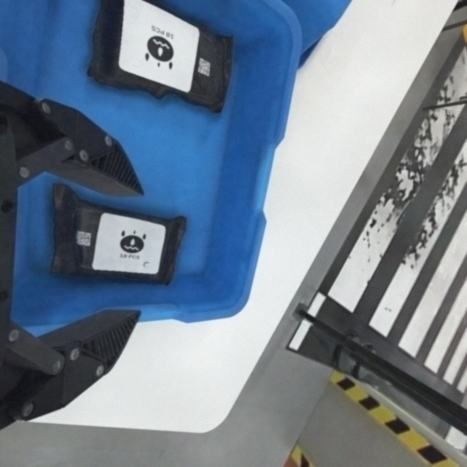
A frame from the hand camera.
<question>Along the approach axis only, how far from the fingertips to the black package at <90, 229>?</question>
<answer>about 36 millimeters</answer>
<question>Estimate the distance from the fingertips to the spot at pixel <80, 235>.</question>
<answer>about 76 millimeters</answer>
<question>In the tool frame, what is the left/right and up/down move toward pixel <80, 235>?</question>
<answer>left 68 millimeters / up 15 millimeters</answer>
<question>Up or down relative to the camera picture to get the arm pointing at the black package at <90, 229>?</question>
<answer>up</answer>
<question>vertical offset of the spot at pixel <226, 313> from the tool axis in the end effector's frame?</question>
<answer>down 67 millimeters</answer>
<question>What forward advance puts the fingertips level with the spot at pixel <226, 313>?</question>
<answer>about 99 millimeters</answer>
